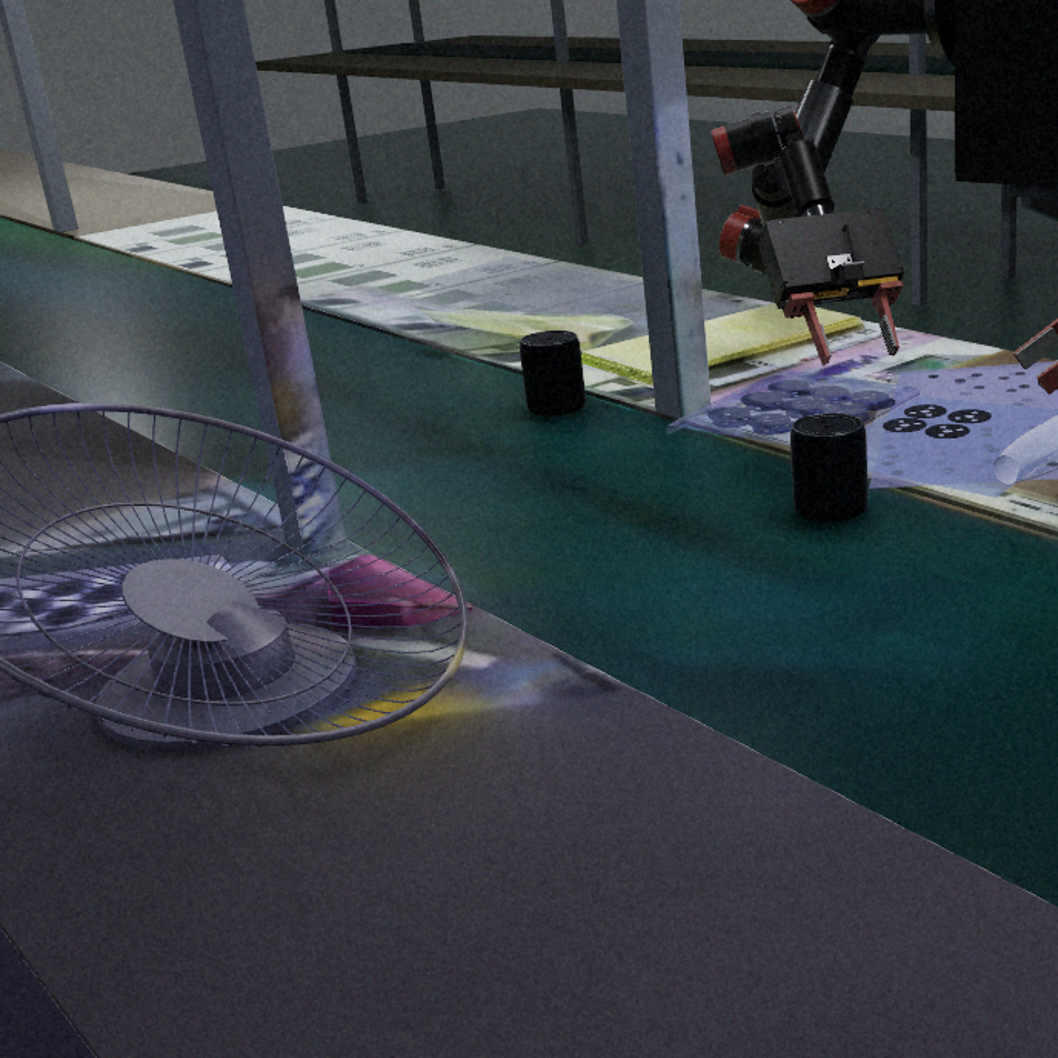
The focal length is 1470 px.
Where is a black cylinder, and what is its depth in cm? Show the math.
Location: (815, 488)
Endpoints: (828, 414), (828, 522)
Span in pixels = 522 - 414 = 108 px
True span ≈ 10.4 cm
Depth = focal length × true span / span in pixels = 1470 × 10.4 / 108 = 141.6 cm
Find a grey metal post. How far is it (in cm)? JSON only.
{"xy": [649, 83], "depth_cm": 149.0}
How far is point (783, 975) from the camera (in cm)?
77.4
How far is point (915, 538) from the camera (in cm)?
130.8
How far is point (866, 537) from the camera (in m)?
1.319
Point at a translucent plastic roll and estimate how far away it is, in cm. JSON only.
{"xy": [1031, 455], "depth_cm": 136.5}
